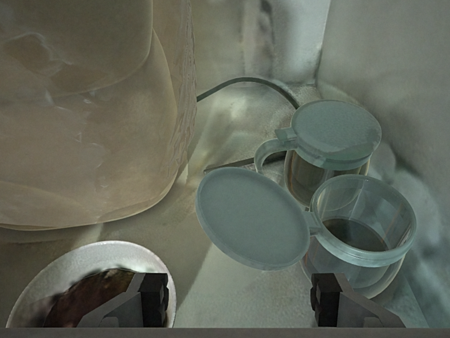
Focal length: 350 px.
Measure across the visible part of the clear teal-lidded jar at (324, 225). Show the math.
True span ~ 15.8 cm
Opposite edges: (196, 192), (410, 248)
Span in the image = sqrt((410 - 196)**2 + (248 - 192)**2) = 221 px
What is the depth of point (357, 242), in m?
0.32
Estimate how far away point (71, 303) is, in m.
0.27
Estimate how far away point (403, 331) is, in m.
0.11
